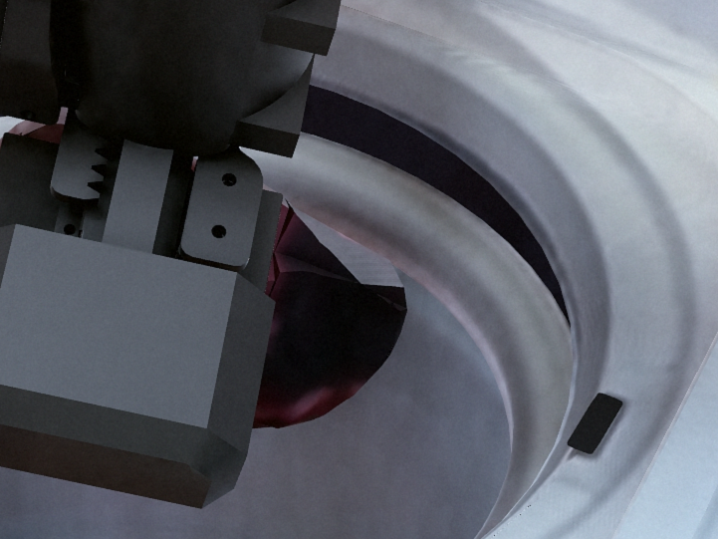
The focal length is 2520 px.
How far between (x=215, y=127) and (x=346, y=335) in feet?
0.404

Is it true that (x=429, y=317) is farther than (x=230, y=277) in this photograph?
Yes

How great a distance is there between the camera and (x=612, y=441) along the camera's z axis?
0.519 metres

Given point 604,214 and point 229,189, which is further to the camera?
point 604,214

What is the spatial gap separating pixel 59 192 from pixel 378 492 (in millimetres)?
220

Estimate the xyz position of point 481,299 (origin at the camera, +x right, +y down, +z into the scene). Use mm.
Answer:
(29, 7, 606)

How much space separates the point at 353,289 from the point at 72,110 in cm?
11.6

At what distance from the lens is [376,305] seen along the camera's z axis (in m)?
0.607

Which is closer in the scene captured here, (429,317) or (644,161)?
(644,161)

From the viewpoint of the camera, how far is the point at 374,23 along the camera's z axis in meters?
0.632

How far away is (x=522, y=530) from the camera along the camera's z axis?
0.496 m

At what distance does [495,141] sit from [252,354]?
0.468 feet

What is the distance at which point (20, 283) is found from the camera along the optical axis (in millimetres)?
478

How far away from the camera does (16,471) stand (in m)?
0.716

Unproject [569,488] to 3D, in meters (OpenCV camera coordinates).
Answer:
(0.042, 0.044, 0.507)

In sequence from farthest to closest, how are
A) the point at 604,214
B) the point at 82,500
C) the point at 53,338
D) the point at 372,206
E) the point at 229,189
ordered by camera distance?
the point at 82,500 > the point at 372,206 > the point at 604,214 > the point at 229,189 > the point at 53,338

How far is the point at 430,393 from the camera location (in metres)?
0.661

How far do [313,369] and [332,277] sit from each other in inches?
0.91

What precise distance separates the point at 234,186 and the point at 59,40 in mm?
50

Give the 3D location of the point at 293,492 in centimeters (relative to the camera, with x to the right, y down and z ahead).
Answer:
(-1.9, 6.4, 71.8)

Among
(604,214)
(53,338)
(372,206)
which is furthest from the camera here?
(372,206)

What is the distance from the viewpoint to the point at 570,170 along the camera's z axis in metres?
0.590

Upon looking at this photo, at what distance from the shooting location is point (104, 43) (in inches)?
18.71
